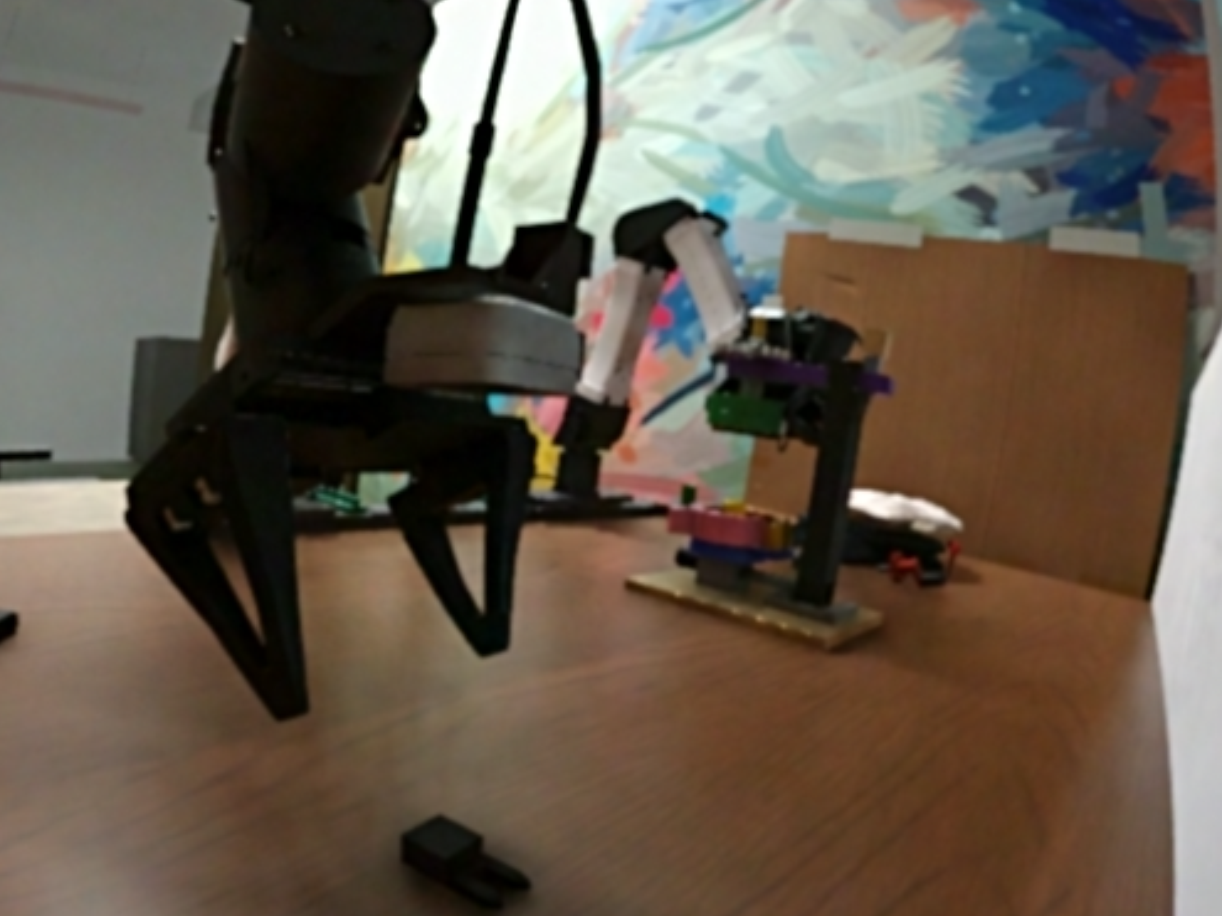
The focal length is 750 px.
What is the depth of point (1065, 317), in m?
1.122
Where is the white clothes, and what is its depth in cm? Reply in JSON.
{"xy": [917, 514], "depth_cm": 96.9}
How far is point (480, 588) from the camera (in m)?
0.603
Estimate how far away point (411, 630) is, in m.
0.474
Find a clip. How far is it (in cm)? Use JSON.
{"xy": [433, 853], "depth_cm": 22.3}
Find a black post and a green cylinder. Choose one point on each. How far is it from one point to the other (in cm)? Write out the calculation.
Black post: at (835, 438), depth: about 59.1 cm
Green cylinder: at (759, 411), depth: about 61.9 cm
Offset across the image: about 6.4 cm
Depth offset = 61.9 - 59.1 = 2.8 cm
Total distance = sqrt(offset across the image^2 + depth offset^2) = sqrt(6.4^2 + 2.8^2) = 7.0 cm
